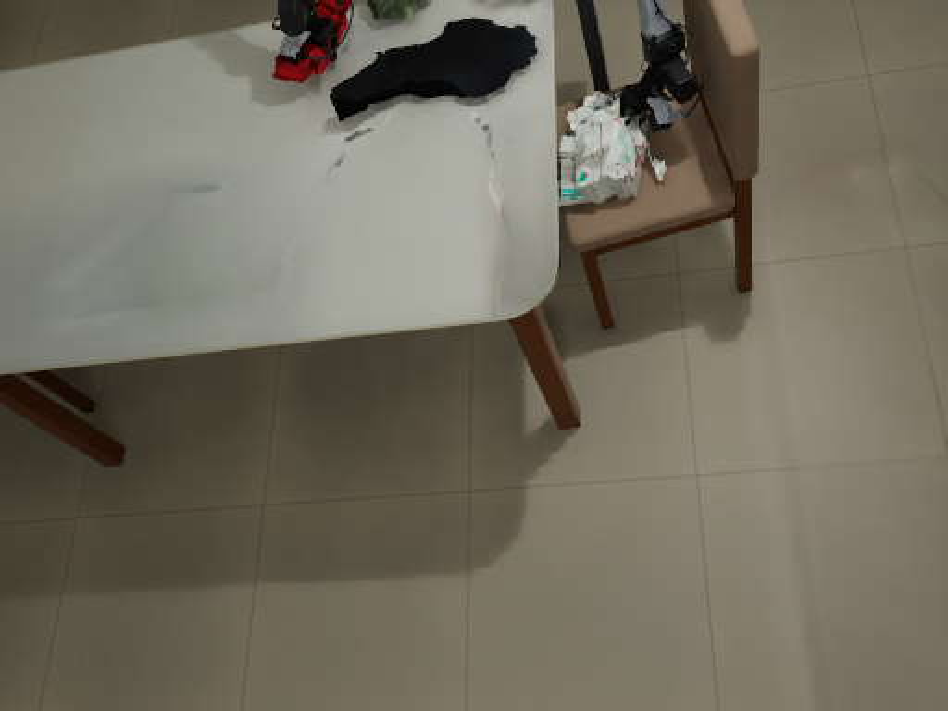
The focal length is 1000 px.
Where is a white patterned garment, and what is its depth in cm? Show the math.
Pixel: (598, 141)
Opposite edges: (559, 148), (649, 148)
Apparent size = 649 - 559 = 90 px
Real size ~ 22.0 cm
Depth = focal length * real size / apparent size = 1000 * 22.0 / 90 = 244.4 cm
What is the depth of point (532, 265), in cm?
200.2
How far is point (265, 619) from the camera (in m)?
2.659
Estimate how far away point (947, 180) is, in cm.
272.8
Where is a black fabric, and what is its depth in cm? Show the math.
Pixel: (445, 60)
Opposite edges: (344, 80), (535, 46)
Apparent size = sqrt((535 - 344)**2 + (80 - 46)**2) = 194 px
Real size ~ 43.2 cm
Depth = focal length * real size / apparent size = 1000 * 43.2 / 194 = 222.7 cm
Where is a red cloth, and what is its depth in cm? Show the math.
Pixel: (300, 73)
Opposite edges: (274, 68), (325, 68)
Apparent size = 325 - 274 = 51 px
Real size ~ 11.7 cm
Depth = focal length * real size / apparent size = 1000 * 11.7 / 51 = 229.4 cm
